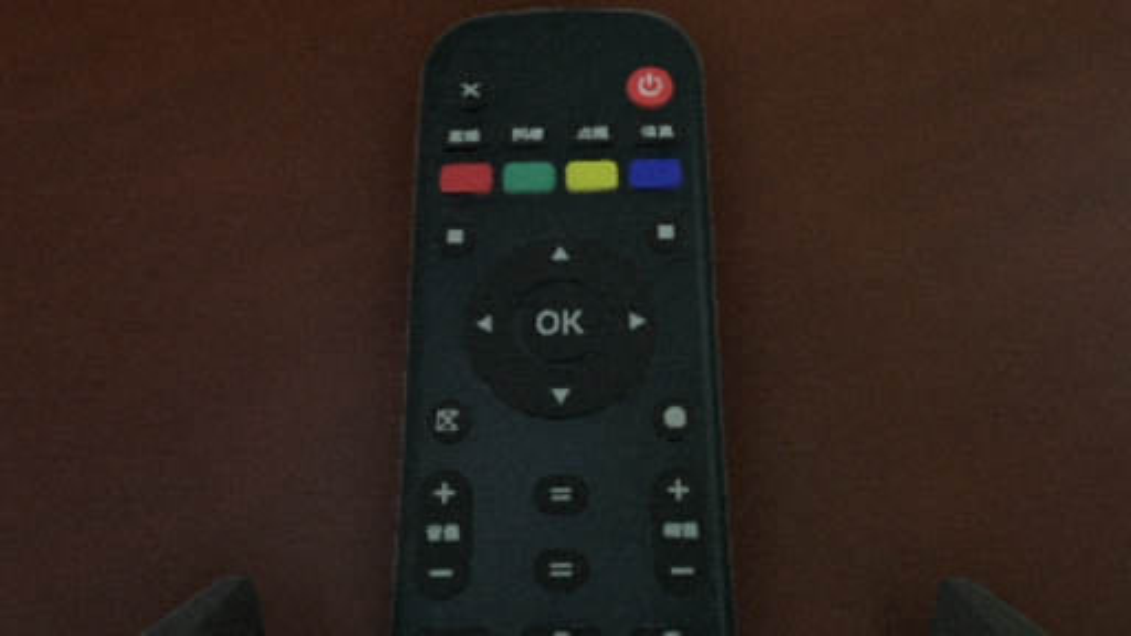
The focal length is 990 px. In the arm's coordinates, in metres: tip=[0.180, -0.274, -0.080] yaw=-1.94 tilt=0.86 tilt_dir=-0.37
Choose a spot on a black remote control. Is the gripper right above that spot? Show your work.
Black remote control: pixel (566, 471)
Going straight down, the gripper lands at: (593, 626)
Error right in the picture: about -0.003 m
Error up in the picture: about 0.018 m
Picture right, in the arm's axes = (cos(yaw), sin(yaw)) = (cos(-1.94), sin(-1.94)) = (-0.361, -0.933)
Picture up, in the arm's axes = (-sin(yaw), cos(yaw)) = (0.933, -0.361)
Move = error right * picture right + error up * picture up = -0.003 * (-0.361, -0.933) + 0.018 * (0.933, -0.361) = (0.018, -0.004) m
Target = tip + move = (0.180, -0.274) + (0.018, -0.004) = (0.198, -0.278) m
Distance to move = sqrt(0.018^2 + (-0.004)^2) = 0.018 m
Lined up (within 0.02 m)? 0.018 < 0.02, so yes
